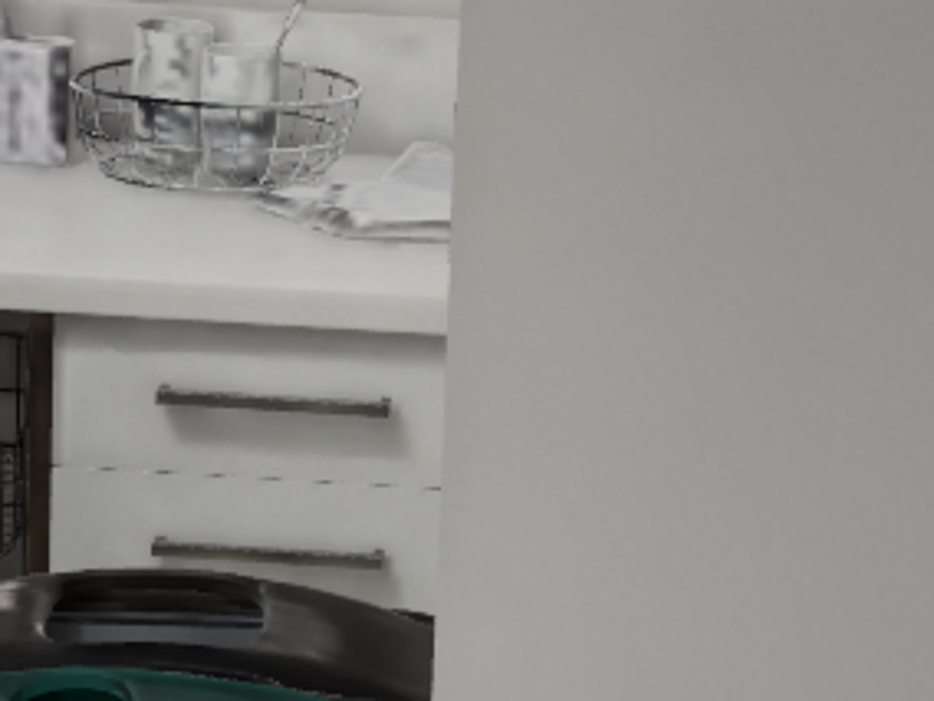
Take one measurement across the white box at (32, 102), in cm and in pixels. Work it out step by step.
Actual span ≈ 13.9 cm
Edge pixels: (32, 37), (32, 163)
Span in pixels = 163 - 37 = 126 px
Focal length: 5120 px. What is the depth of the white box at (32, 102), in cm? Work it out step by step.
Depth = focal length · actual span / span in pixels = 5120 · 13.9 / 126 = 564.8 cm
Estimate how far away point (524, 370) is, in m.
3.815
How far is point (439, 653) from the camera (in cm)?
388.7
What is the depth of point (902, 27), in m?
3.717
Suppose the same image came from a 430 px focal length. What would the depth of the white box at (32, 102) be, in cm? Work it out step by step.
Depth = focal length · actual span / span in pixels = 430 · 13.9 / 126 = 47.4 cm
